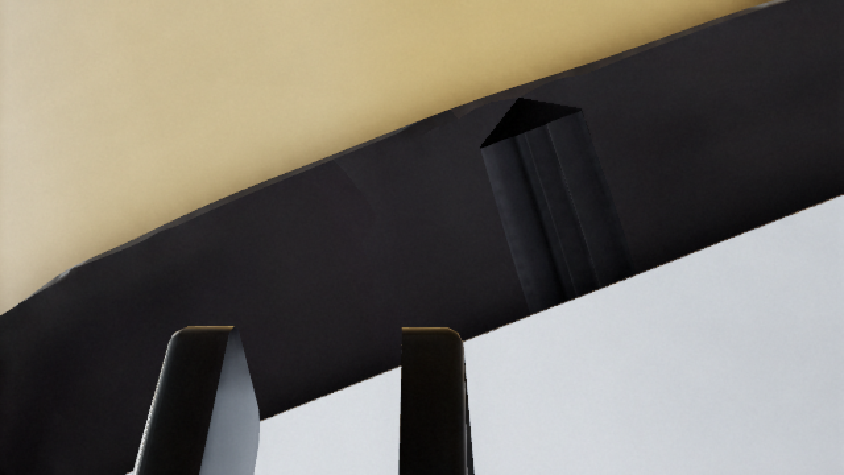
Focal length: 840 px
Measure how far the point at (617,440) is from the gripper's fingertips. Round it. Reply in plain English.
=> The distance separating the point at (617,440) from the fingertips is 2 inches.
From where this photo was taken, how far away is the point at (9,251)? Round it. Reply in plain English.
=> Judging by eye, the point at (9,251) is 8 inches from the camera.
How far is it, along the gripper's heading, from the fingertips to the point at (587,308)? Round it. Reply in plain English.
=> Along the tool axis, the point at (587,308) sits beyond the tool tip by 1 inch.
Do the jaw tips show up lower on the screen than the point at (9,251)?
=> Yes.
